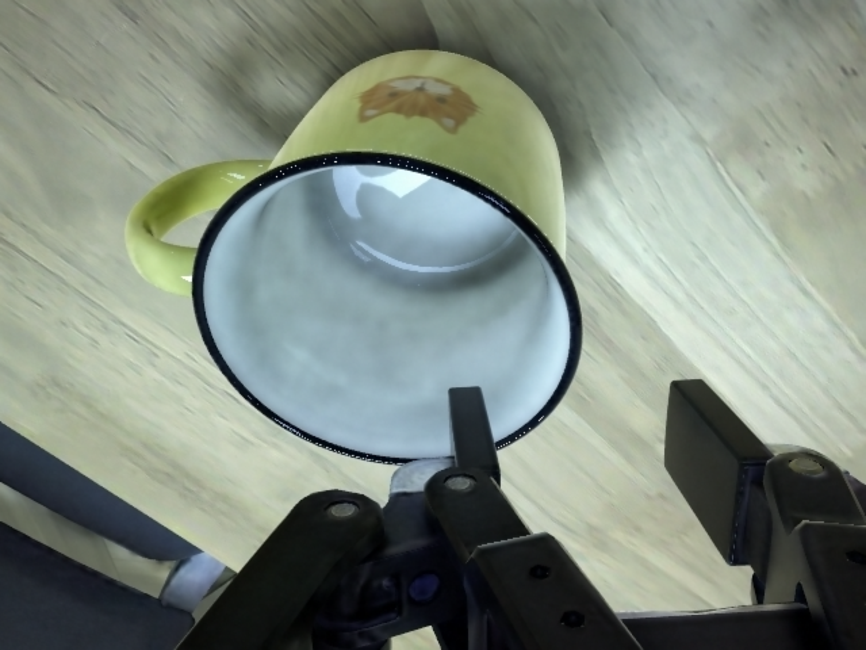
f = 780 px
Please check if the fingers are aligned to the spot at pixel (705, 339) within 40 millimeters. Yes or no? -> No
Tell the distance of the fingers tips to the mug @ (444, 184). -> Distance is 104 millimeters.
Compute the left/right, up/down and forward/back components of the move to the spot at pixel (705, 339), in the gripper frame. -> In the end effector's own frame, reaching the spot at pixel (705, 339) takes a move of 72 millimeters right, 23 millimeters down and 111 millimeters forward.
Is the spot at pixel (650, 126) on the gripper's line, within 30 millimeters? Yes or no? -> No
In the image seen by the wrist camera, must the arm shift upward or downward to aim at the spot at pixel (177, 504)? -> Shift down, then it points at the spot at pixel (177, 504).
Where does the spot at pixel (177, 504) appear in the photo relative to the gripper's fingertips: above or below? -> In the photo, the spot at pixel (177, 504) is below the gripper's fingertips.
